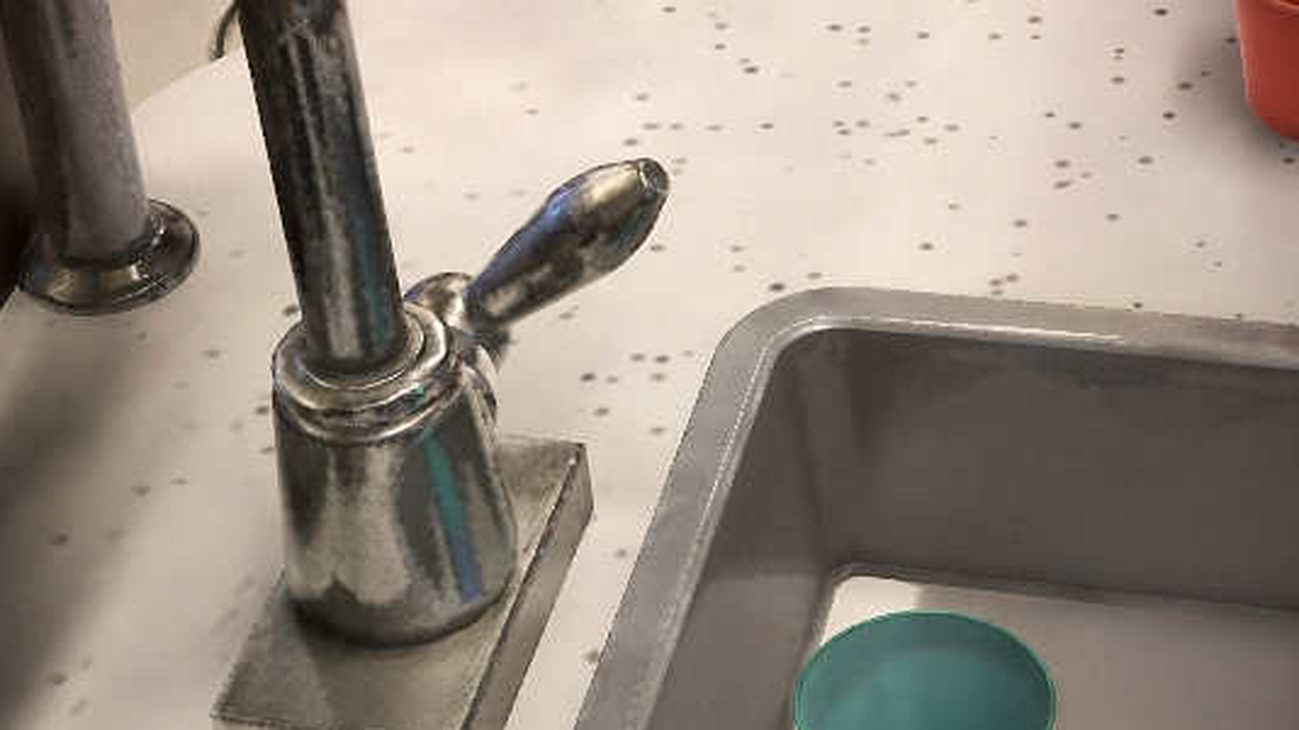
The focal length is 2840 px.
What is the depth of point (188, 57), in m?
1.811
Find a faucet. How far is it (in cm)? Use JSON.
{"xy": [280, 54], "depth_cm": 48.0}
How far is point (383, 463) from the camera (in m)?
0.527
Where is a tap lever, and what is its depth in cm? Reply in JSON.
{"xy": [538, 273], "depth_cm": 56.1}
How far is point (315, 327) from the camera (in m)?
0.521
